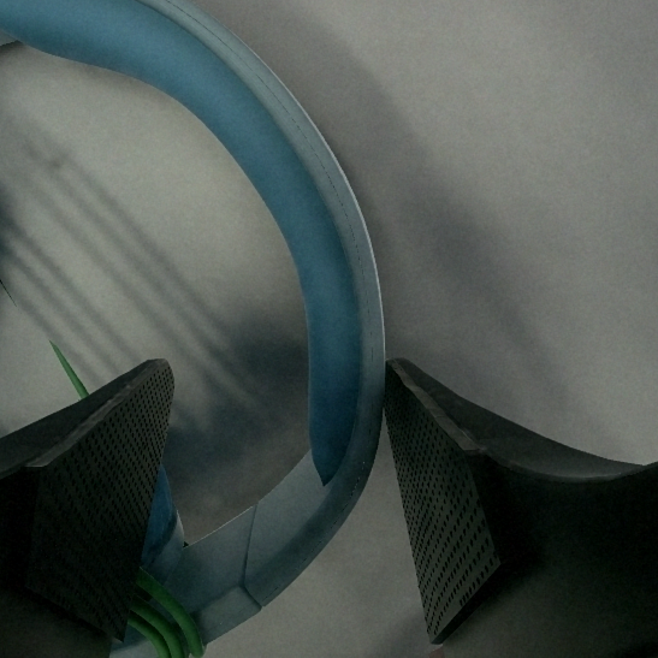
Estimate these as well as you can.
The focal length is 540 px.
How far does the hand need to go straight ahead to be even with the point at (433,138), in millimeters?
57 mm
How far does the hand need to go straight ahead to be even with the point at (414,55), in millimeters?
69 mm
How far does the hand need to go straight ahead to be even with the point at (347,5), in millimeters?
77 mm
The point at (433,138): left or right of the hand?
right
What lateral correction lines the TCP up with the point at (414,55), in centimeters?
4 cm to the right
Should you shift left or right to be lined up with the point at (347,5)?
right
